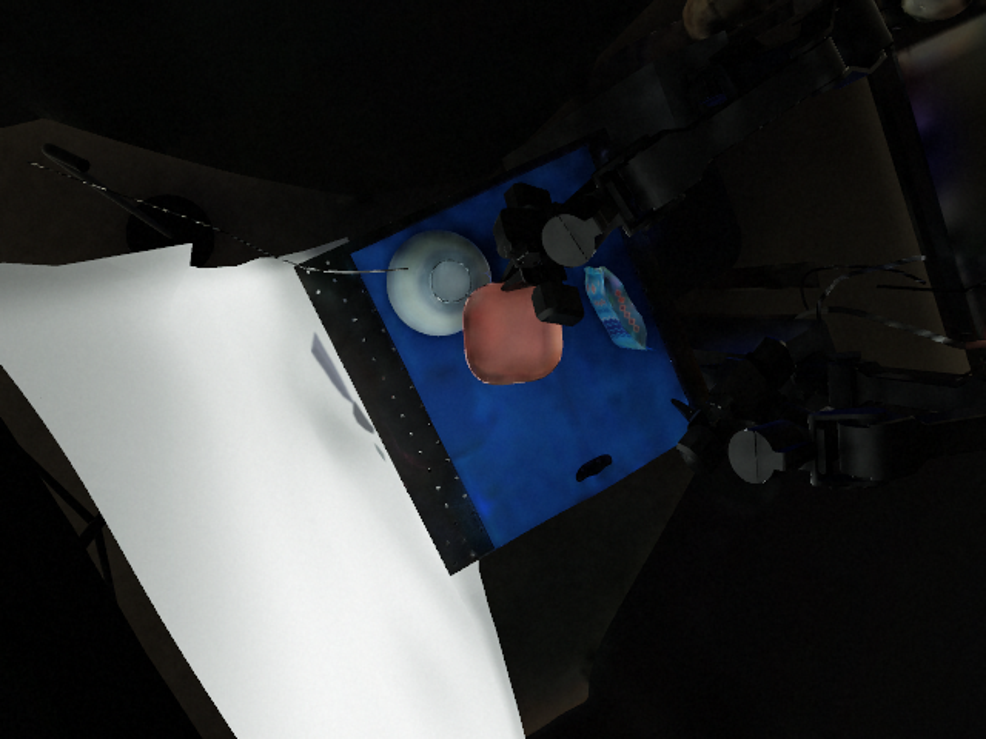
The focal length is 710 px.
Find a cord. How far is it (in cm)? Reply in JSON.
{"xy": [877, 317], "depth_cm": 141.0}
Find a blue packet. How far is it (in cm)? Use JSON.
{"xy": [615, 299], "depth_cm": 100.5}
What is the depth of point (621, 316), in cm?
100.9
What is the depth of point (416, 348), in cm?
99.8
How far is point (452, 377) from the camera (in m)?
1.018
